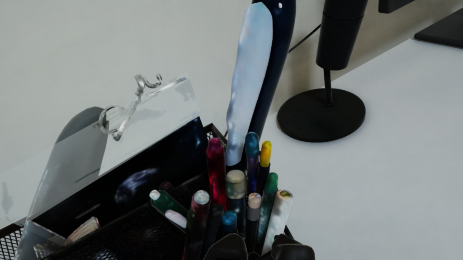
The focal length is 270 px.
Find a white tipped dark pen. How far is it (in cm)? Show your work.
Position in the image: (191, 250)
Edges: (186, 223), (205, 227)
Size in the image = sqrt((205 - 186)^2 + (227 - 223)^2) = 19 px
True size: about 1.1 cm
Depth = focal length * true size / size in the image = 270 * 1.1 / 19 = 15.6 cm
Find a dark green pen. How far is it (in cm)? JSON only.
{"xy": [173, 215], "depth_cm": 13.9}
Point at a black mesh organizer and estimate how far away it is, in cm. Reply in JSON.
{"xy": [60, 253], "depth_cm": 14.9}
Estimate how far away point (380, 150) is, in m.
0.296
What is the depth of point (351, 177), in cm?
28.0
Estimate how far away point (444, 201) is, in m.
0.235
